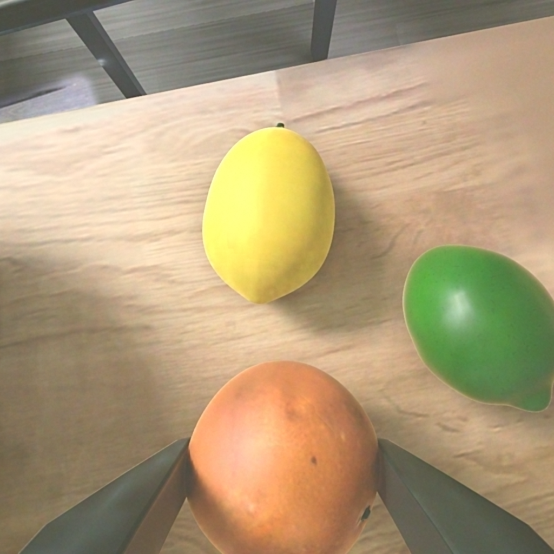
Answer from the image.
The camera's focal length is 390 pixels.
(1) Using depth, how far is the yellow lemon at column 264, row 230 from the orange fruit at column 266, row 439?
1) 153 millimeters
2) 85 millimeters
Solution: 2
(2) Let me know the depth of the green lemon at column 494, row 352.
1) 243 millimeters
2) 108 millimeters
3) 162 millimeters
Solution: 3
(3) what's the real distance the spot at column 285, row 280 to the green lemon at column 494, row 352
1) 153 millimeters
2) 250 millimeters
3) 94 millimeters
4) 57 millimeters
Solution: 3
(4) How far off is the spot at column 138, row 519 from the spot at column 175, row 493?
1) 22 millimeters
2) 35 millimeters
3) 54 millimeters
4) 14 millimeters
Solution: 2
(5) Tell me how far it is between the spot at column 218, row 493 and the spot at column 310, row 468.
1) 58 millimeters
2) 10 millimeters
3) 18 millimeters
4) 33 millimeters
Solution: 4
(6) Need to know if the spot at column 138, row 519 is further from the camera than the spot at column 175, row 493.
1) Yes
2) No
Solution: 2
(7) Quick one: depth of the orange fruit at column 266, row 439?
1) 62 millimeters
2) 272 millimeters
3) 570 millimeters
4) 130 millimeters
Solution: 4
